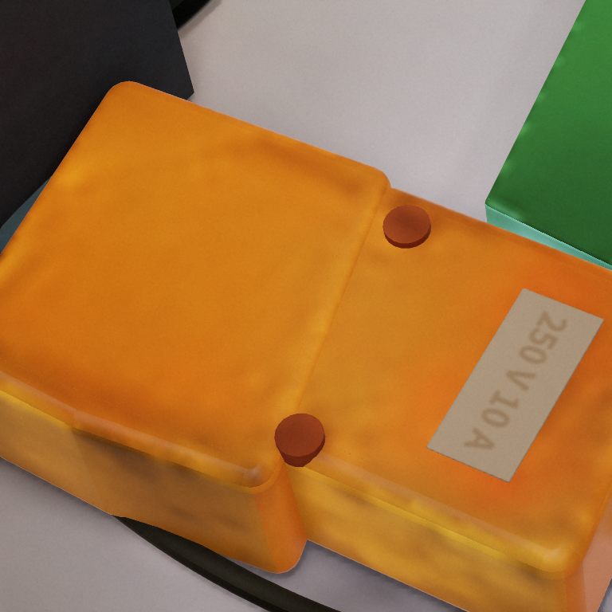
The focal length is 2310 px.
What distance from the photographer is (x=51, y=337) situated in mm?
573

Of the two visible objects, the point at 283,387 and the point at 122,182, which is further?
the point at 122,182

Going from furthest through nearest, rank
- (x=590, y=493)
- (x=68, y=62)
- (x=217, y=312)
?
(x=68, y=62) → (x=217, y=312) → (x=590, y=493)

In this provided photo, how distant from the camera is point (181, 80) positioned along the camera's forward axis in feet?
2.18

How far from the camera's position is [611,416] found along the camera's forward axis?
0.54 metres

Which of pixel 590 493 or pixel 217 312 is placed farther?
pixel 217 312

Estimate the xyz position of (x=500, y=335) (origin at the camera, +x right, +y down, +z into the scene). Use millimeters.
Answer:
(47, 7, 557)

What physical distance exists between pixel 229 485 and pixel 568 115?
0.14 m

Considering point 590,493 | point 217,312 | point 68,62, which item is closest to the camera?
point 590,493

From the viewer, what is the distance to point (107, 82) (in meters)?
0.64

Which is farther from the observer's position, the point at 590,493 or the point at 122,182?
the point at 122,182

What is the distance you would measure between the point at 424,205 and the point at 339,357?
0.161ft

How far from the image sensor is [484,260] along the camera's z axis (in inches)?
22.48

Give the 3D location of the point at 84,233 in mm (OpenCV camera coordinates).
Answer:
(-56, -19, 590)

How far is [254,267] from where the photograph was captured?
1.893 feet

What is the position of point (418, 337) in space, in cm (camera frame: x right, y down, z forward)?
(2.7, 0.8, 56.1)

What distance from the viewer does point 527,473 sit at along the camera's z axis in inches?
21.08

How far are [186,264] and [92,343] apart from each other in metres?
0.03

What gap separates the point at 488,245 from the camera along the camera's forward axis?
1.881 feet

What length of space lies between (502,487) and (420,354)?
4.2 cm

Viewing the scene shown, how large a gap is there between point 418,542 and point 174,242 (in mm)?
101

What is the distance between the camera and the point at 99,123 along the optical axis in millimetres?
610

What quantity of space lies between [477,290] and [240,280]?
0.194 ft
